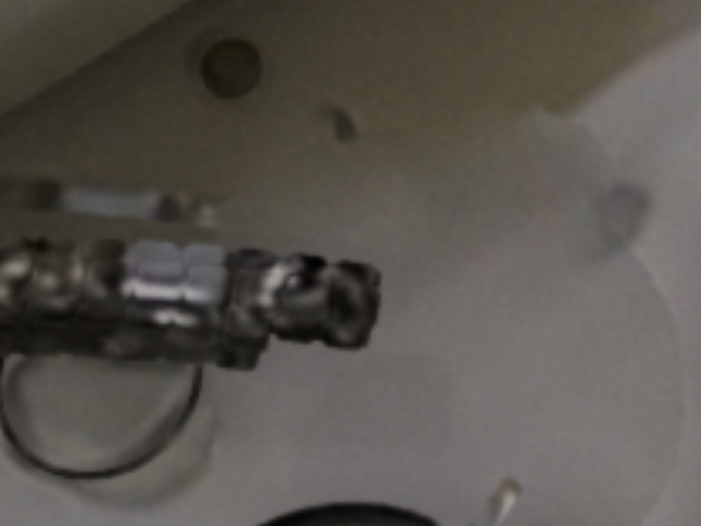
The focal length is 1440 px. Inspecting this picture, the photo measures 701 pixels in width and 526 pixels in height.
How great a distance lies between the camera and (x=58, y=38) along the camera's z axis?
0.436 ft

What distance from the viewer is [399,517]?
0.13 m

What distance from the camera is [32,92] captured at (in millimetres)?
139

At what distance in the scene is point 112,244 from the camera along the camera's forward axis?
132 millimetres

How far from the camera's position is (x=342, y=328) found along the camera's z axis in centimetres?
13.0

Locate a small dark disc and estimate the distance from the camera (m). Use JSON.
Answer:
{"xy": [240, 72], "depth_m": 0.147}

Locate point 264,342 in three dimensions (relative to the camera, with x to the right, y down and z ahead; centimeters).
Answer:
(-0.8, 0.8, 13.8)

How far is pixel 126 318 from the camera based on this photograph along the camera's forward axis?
0.13 meters

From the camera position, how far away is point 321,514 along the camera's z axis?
12.9 centimetres

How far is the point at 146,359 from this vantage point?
5.47 inches
